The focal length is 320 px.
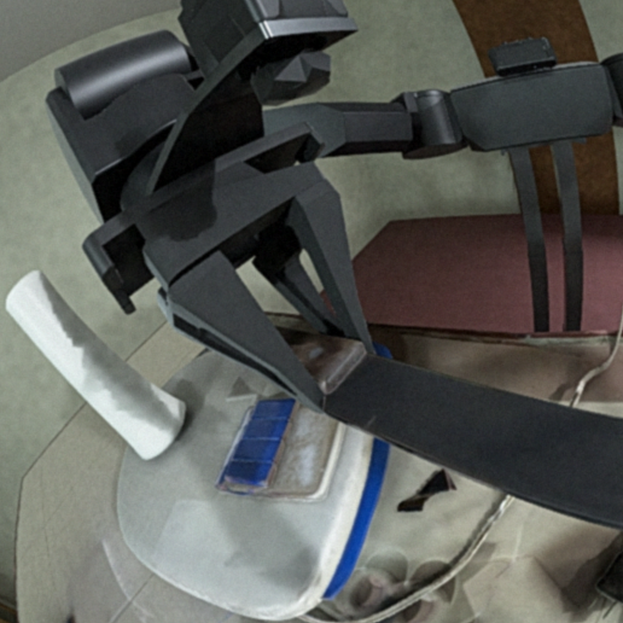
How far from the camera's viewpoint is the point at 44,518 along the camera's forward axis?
14.29 inches

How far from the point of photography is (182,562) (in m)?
0.175

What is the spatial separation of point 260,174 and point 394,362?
8.6cm

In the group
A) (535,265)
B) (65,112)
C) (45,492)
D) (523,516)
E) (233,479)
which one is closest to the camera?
(65,112)

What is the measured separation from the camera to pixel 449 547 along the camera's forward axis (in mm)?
158

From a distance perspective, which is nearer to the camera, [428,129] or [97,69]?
[97,69]

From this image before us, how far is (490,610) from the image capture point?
11.1 centimetres

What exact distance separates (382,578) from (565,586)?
0.392 feet

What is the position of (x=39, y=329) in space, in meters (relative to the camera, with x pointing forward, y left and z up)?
(0.219, 0.244, -0.018)

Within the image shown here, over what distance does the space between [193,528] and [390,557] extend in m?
0.144

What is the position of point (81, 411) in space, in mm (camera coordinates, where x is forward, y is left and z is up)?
(627, 561, -243)

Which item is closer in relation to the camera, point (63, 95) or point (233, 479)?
point (63, 95)

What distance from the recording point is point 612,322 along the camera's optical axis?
1.168 meters

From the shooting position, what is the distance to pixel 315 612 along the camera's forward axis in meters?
0.158

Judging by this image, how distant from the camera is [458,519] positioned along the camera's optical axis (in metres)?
0.171

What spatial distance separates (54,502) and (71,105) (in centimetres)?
64.3

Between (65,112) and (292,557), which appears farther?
(292,557)

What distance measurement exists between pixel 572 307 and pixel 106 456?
105.2 cm

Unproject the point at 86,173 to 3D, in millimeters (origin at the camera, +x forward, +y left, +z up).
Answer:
(86, 79, 46)

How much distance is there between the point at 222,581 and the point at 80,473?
45.8cm

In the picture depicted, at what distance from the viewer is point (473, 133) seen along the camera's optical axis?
0.418 meters

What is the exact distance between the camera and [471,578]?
0.440ft

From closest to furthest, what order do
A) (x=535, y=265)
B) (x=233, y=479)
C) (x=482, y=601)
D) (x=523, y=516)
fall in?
(x=482, y=601)
(x=523, y=516)
(x=233, y=479)
(x=535, y=265)
